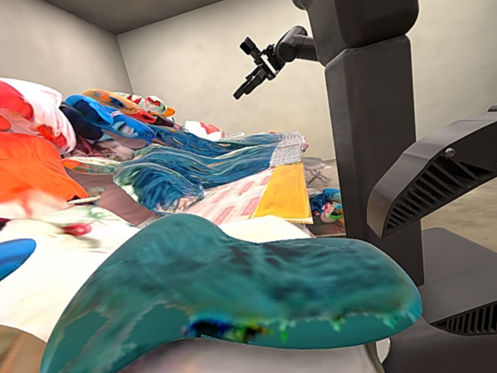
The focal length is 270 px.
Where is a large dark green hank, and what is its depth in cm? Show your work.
Pixel: (186, 277)
Endpoints: (60, 316), (390, 257)
Apparent span = √((390 − 60)² + (316 − 257)²) = 335 px
Physical span ≈ 17.7 cm
Distance = focal length × physical span / apparent span = 270 × 17.7 / 335 = 14.3 cm
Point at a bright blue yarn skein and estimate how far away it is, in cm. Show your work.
Pixel: (85, 105)
Endpoints: (72, 94), (110, 125)
Apparent span = √((110 − 72)² + (125 − 94)²) = 49 px
Physical span ≈ 11.4 cm
Distance = focal length × physical span / apparent span = 270 × 11.4 / 49 = 62.8 cm
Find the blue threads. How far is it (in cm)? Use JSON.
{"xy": [168, 192], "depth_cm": 43.1}
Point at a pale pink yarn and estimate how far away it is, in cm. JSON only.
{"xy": [35, 101], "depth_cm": 42.4}
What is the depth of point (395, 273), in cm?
14.3
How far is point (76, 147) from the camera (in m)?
0.517
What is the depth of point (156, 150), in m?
0.570
